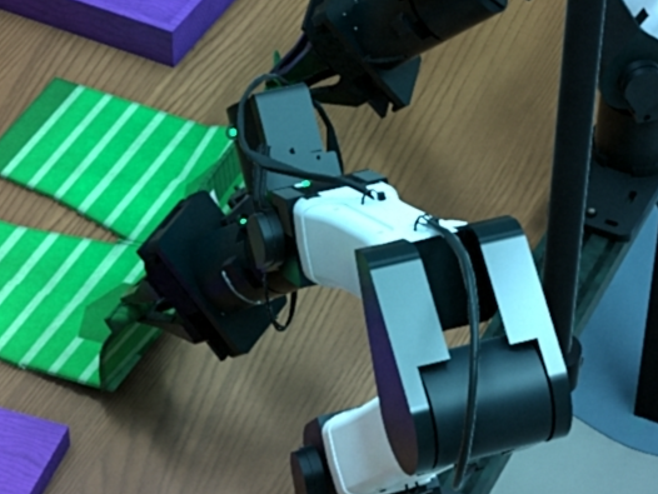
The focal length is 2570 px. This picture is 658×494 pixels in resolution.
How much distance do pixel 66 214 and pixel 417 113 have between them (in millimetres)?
308

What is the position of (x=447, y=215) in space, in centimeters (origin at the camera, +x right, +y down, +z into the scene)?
(9.3, -2.5, 202.9)

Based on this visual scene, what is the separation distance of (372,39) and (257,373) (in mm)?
261

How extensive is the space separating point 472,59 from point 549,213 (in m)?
0.43

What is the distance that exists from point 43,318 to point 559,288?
0.40m

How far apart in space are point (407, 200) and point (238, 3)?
292mm

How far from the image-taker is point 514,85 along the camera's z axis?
7.053 ft

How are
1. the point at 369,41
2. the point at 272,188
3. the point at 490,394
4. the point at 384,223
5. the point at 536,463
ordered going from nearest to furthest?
1. the point at 490,394
2. the point at 384,223
3. the point at 272,188
4. the point at 369,41
5. the point at 536,463

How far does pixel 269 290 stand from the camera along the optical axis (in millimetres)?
1702

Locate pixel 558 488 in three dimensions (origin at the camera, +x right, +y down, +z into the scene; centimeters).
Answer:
(25.1, 26.4, 281.0)

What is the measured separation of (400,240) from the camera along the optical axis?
1.40m

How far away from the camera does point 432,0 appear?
1.86m

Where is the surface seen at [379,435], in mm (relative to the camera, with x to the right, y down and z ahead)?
(30, 111, 1515)

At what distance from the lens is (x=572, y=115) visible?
5.578ft

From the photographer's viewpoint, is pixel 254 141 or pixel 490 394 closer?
pixel 490 394

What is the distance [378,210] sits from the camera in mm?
1505

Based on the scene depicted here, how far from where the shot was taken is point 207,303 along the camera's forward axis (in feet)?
5.69

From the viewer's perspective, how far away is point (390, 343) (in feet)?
4.51

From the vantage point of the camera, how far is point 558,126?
1.72 meters

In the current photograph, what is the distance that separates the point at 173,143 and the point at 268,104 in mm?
431

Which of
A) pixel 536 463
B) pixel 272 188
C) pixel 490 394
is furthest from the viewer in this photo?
pixel 536 463

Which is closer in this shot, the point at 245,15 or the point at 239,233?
the point at 239,233

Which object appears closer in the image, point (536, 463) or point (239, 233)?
point (239, 233)
